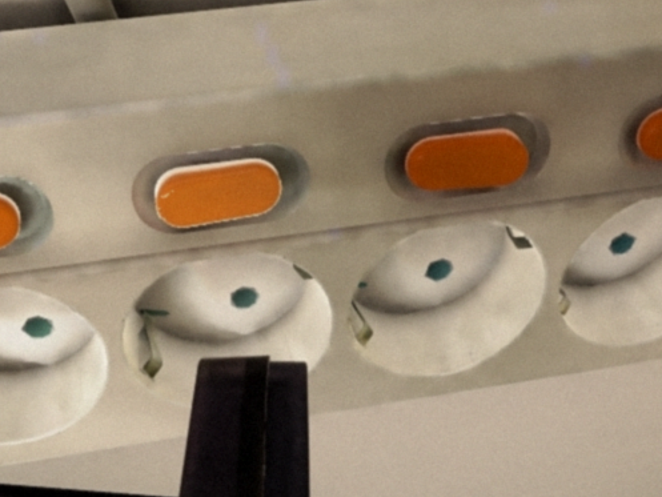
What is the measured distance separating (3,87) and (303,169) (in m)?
0.05

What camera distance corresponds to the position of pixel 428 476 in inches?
10.94

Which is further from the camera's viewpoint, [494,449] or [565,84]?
[494,449]

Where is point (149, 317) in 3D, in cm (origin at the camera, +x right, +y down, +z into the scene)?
(-3.7, 1.4, 17.7)

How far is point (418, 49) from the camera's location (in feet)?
0.47

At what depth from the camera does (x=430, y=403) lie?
25.5 cm

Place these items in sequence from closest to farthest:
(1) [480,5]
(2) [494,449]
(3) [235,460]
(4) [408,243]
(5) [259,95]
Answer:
(3) [235,460] < (5) [259,95] < (1) [480,5] < (4) [408,243] < (2) [494,449]

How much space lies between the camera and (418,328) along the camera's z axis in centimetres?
18.9

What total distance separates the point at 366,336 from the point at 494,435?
0.11 m

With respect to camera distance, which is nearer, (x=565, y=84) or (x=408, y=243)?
(x=565, y=84)

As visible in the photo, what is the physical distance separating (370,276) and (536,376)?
0.04 meters

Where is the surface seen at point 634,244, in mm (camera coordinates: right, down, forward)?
(66, -1, 194)

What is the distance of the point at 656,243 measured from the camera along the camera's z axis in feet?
0.64

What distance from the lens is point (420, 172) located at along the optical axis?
14.6 cm

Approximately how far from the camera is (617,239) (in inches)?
7.57

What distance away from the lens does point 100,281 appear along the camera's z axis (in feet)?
0.48

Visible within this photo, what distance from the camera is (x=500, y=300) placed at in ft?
0.60

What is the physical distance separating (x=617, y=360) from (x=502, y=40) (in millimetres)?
78

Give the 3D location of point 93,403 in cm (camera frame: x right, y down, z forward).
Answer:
(-4.5, 2.9, 16.4)

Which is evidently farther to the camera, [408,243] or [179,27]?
[408,243]

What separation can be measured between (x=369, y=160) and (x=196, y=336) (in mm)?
62

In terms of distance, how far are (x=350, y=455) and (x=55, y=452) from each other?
11.4 cm

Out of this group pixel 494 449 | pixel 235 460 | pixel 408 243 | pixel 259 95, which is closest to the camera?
pixel 235 460
